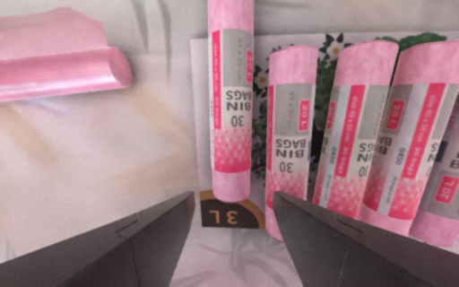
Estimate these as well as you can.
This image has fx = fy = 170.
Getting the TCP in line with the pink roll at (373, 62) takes 71 millimeters right and 71 millimeters up.
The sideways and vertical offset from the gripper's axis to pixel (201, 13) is 22 millimeters left and 107 millimeters up.
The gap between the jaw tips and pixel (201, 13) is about 122 millimeters.
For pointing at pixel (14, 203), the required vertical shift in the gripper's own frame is down.
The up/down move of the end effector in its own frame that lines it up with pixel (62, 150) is 12 millimeters up.
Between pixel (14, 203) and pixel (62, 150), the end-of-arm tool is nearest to pixel (62, 150).
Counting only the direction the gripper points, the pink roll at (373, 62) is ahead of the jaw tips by 13 millimeters.
